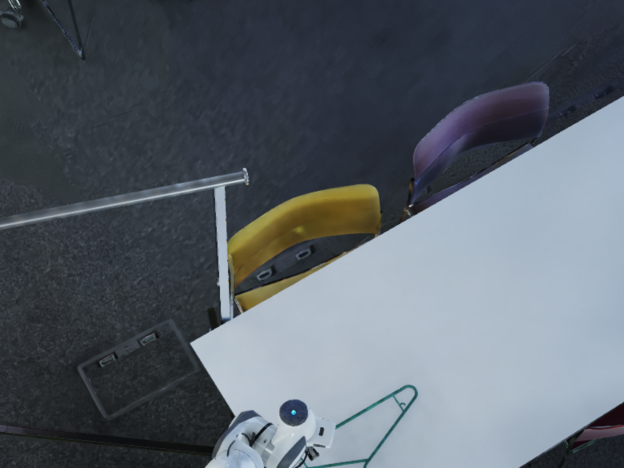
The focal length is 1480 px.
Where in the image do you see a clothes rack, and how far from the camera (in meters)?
[138,197], 3.237 meters

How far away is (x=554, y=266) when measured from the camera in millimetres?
4147

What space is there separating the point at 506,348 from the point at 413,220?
17.61 inches

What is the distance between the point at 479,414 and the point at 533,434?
150mm

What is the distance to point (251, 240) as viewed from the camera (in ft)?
13.754

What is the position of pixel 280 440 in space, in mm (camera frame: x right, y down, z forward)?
(-75, 491, 3535)

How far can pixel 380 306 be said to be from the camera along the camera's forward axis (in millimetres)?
4080

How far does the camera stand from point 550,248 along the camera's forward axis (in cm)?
416.8

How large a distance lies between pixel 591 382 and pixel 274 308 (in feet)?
2.884

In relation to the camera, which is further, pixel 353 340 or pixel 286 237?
pixel 286 237

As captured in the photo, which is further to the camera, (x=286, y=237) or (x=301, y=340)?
(x=286, y=237)

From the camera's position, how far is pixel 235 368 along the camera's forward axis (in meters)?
3.996

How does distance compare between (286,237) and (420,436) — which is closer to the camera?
(420,436)

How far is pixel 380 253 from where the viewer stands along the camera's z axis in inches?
163.12

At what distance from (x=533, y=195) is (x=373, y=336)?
2.069ft

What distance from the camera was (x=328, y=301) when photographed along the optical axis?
13.390 feet

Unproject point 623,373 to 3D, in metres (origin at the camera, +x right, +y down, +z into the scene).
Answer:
(0.842, 0.375, 4.031)

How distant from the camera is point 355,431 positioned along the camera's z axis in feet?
12.924
